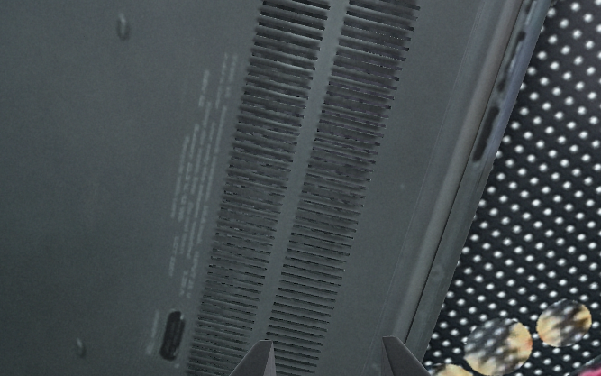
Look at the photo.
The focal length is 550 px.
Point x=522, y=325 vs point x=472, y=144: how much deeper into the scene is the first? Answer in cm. Approx. 5.3 cm
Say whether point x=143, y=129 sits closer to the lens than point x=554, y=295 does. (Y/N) Y
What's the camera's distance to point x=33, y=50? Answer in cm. Approx. 16.7 cm
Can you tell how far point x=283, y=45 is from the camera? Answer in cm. Approx. 16.4 cm
